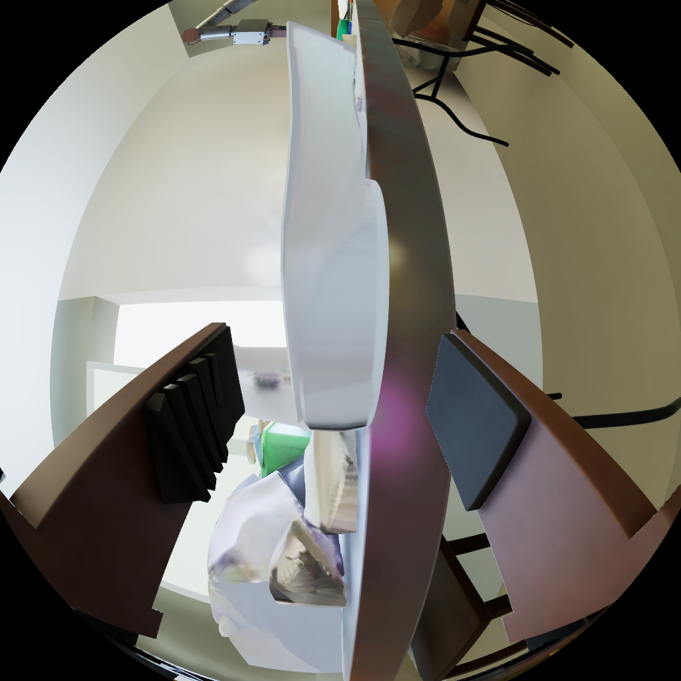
farthest of the white elastic roll located at (350, 227) and point (241, 358) = Point (241, 358)
farthest of point (292, 535) and point (342, 385) = Point (292, 535)
farthest of point (131, 386) and point (289, 482) = Point (289, 482)
farthest of point (361, 272) and point (330, 584) = Point (330, 584)
